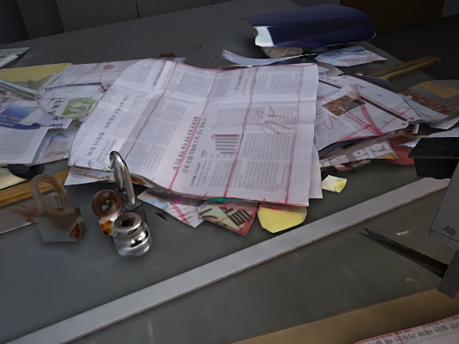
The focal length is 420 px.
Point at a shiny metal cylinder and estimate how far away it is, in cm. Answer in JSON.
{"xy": [130, 234], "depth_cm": 47.1}
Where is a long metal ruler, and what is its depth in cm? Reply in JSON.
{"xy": [263, 250], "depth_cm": 46.6}
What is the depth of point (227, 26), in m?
1.164
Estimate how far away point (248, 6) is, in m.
1.302
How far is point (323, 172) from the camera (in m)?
0.575
